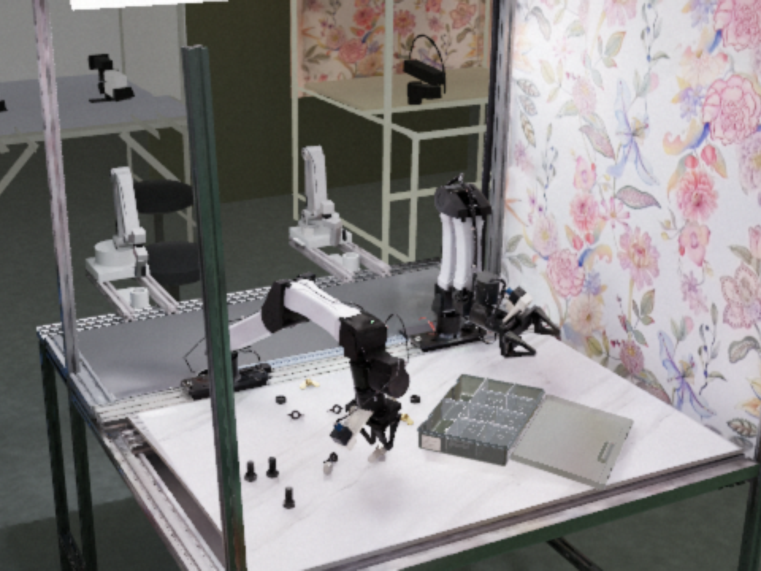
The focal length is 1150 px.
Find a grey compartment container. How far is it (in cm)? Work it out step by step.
Location: (550, 424)
Endpoints: (434, 408), (621, 450)
Apparent size = sqrt((621 - 434)^2 + (450 - 408)^2) = 192 px
Actual size ≈ 40.2 cm
Distance = focal length * actual size / apparent size = 1150 * 40.2 / 192 = 240.8 cm
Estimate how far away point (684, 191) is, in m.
2.535
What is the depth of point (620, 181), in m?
2.729
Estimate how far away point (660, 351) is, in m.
2.695
